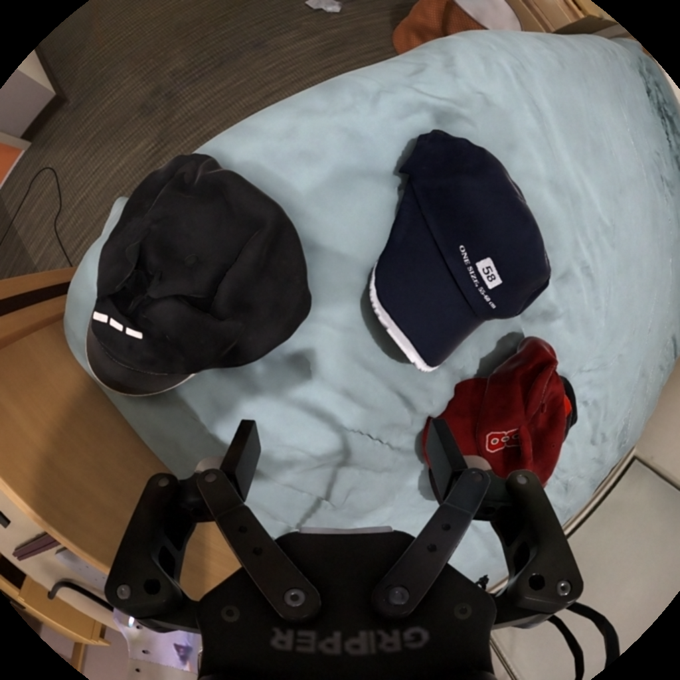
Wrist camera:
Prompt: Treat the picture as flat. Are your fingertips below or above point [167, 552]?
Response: Above

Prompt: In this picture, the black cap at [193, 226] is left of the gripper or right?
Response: Left

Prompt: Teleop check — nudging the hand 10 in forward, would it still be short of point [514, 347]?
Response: No

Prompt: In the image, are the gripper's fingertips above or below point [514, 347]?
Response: Below

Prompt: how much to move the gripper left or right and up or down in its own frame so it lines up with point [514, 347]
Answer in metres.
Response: Right: 0.240 m and down: 0.041 m

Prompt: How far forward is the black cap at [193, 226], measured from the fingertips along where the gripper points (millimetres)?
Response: 80 mm

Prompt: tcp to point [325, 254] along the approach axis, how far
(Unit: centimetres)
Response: 13.5 cm

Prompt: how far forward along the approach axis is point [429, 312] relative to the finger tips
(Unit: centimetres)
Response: 12.1 cm

